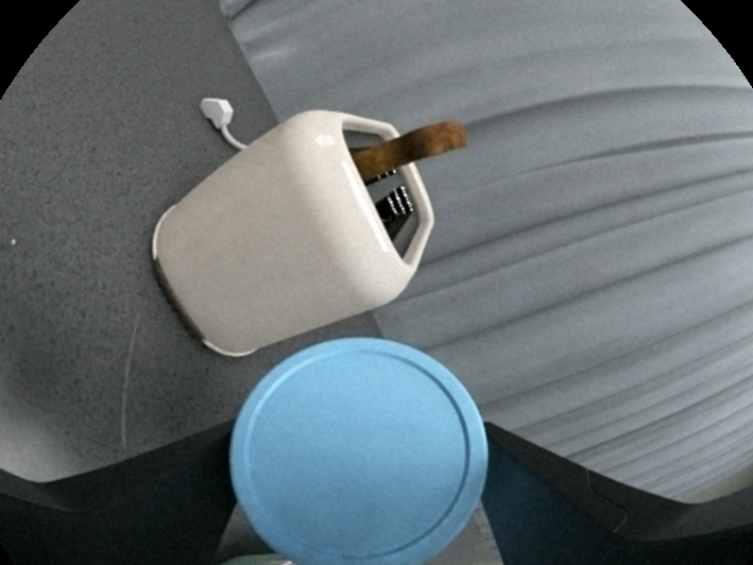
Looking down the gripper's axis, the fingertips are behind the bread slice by 3.6 inches.
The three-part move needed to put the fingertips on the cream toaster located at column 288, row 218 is 1.4 inches to the left, 2.7 inches up and 3.0 inches forward.
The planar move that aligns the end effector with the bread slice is 1.4 inches to the right and 4.4 inches up.
